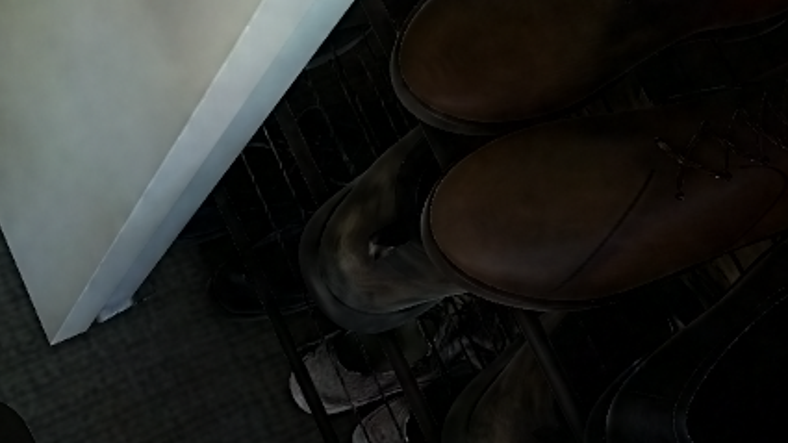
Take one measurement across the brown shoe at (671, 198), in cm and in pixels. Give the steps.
Actual size: about 9.5 cm
Edges: (647, 107), (691, 270)
Size in the image = sqrt((691 - 647)^2 + (270 - 107)^2) = 169 px
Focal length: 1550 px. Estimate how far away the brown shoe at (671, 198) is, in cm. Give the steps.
Distance from the camera = focal length * actual size / size in the image = 1550 * 9.5 / 169 = 87.1 cm
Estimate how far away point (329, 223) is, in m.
1.04
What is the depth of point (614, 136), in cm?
86.3
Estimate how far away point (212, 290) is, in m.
1.36
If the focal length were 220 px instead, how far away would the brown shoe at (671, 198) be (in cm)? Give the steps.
Distance from the camera = focal length * actual size / size in the image = 220 * 9.5 / 169 = 12.4 cm
